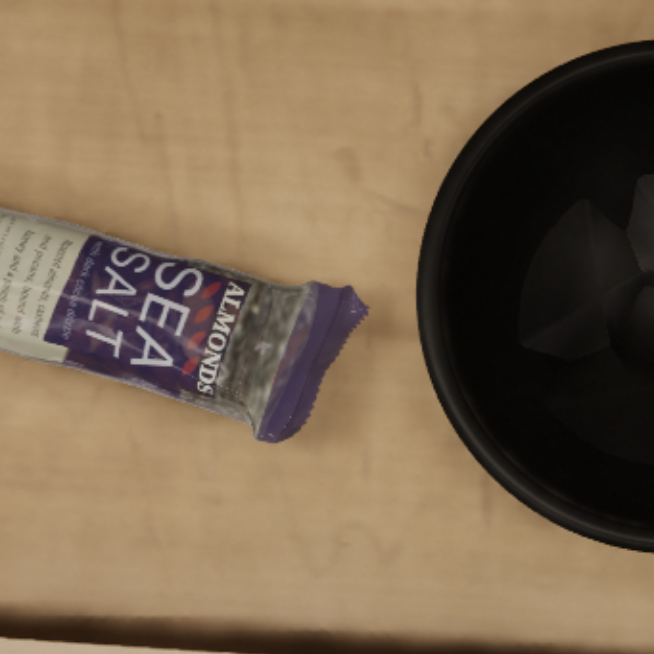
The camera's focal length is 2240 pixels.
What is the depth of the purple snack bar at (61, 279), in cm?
58.0
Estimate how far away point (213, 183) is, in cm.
59.7
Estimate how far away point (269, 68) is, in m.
0.60
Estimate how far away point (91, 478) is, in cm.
58.7
